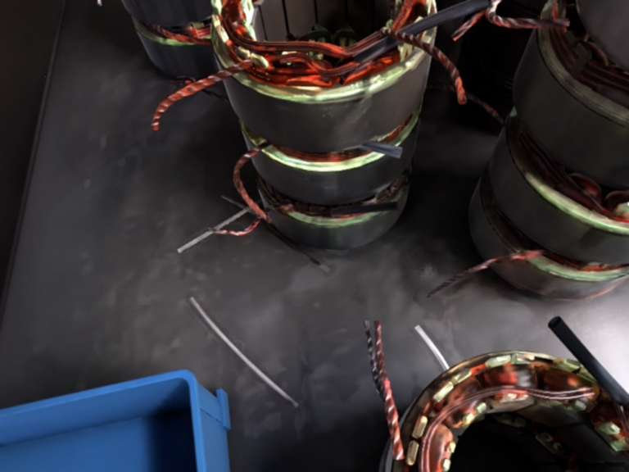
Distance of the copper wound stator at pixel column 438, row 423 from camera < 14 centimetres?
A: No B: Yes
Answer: A
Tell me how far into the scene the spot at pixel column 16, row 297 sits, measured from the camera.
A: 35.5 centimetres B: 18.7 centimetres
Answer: A
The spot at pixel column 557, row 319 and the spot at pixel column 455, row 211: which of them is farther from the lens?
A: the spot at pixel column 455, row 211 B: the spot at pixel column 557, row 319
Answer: A
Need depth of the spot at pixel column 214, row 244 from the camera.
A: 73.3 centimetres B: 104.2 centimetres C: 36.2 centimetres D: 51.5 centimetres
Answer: C
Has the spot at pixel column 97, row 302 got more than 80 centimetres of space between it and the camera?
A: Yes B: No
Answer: B
